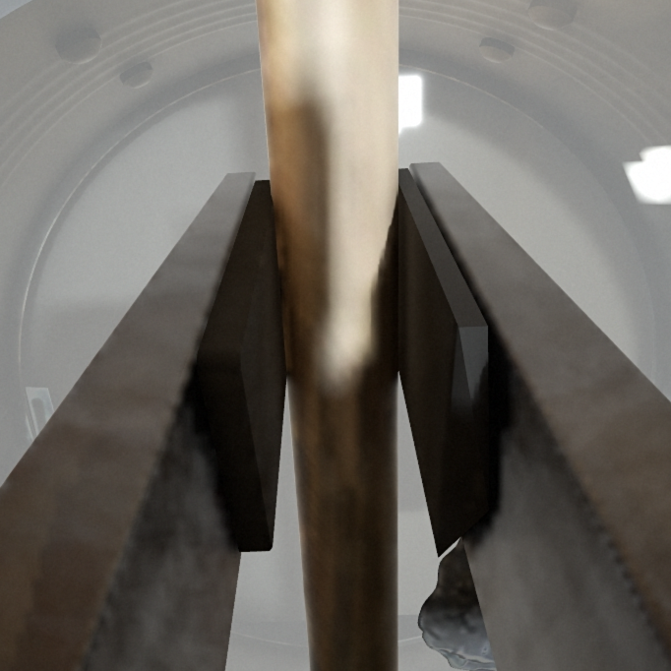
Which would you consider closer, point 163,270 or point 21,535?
point 21,535

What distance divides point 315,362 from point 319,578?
0.112ft

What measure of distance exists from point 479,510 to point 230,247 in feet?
0.104

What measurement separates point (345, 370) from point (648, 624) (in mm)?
45

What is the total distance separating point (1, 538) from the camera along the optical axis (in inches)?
0.89

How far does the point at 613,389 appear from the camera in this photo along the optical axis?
0.030 metres

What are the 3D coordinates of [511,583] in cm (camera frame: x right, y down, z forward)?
(1.2, 1.7, 3.5)

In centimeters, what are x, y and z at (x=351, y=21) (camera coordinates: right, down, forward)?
(0.2, -3.1, 5.1)

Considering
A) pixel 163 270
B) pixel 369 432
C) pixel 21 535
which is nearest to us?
pixel 21 535

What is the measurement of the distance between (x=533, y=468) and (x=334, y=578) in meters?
0.053

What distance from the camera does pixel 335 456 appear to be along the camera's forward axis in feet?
0.219

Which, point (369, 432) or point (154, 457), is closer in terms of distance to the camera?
point (154, 457)

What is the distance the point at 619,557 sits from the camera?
0.022 metres

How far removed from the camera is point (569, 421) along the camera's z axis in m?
0.028

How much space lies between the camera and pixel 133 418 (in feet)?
0.095

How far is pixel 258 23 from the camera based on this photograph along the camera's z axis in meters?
0.055

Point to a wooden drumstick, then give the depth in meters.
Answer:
(331, 269), 0.059 meters

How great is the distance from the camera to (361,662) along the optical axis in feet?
0.258
